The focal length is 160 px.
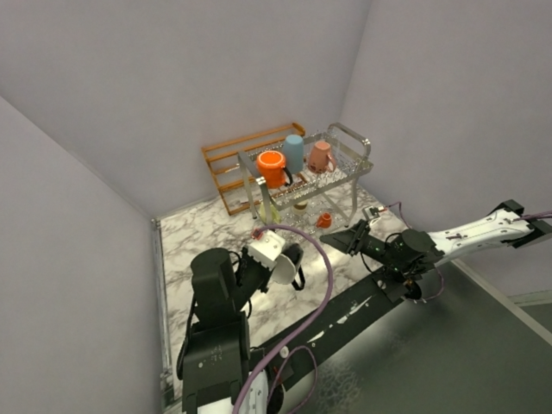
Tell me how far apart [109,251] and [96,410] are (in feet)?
1.268

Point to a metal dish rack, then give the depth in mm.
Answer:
[247, 159], 479 mm

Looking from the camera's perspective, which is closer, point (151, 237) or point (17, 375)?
point (17, 375)

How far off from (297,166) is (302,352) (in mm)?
604

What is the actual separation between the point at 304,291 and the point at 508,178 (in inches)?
30.06

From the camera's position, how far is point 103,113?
52.7 centimetres

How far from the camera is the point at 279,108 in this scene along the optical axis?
0.780 meters

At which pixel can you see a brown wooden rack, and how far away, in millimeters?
(235, 190), 955 millimeters

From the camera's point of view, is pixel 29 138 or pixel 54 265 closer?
pixel 54 265

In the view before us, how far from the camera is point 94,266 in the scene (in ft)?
1.542

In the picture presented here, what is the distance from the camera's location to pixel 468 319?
0.575 meters

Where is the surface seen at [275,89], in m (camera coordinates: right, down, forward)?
(-0.002, -0.516, 0.713)

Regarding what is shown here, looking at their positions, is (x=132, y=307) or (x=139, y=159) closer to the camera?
(x=132, y=307)

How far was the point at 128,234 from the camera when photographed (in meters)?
0.673

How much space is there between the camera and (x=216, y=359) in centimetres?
19.3

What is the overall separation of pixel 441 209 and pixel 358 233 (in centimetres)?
59.0

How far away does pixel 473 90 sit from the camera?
1.669ft

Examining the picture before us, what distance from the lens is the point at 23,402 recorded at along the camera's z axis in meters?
0.260

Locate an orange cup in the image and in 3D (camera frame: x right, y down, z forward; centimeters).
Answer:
(272, 174), at (-0.9, -9.2, 46.4)

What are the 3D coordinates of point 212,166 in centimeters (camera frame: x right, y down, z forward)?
(-32.5, -20.6, 83.4)

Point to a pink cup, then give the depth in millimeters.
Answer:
[321,165], 520 millimeters
